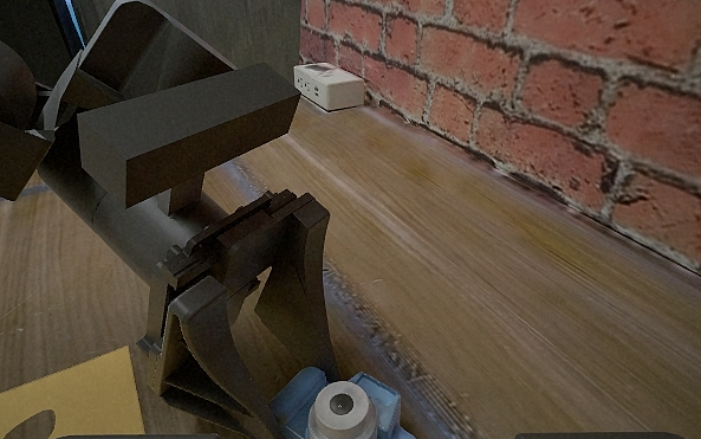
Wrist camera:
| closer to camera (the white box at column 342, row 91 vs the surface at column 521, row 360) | the surface at column 521, row 360 |
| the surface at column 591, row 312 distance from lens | 336 millimetres |
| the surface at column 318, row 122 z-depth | 688 millimetres |
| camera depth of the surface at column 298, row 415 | 242 millimetres |
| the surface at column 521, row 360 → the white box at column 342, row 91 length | 535 millimetres |
